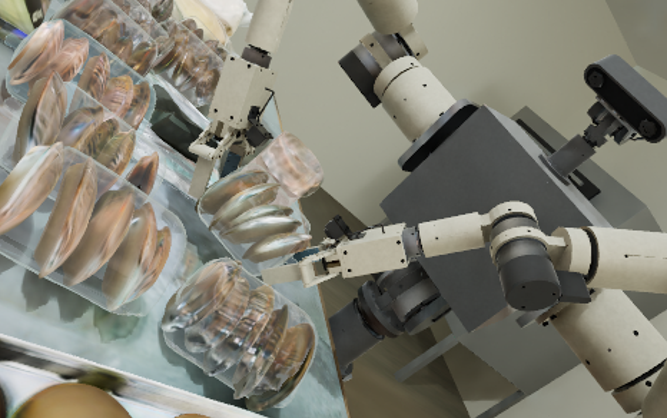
Where along the depth axis is the spot at pixel (421, 139), counting from the camera, in centimetres? Digits only. 93.3
How far away does the spot at pixel (93, 394) sit from the point where this was shot, in centimetres? Digits only. 36.5
How far apart are the spot at pixel (242, 229) and the spot at pixel (567, 165) in real space, point to point, in centimetres? Digits only. 55.2
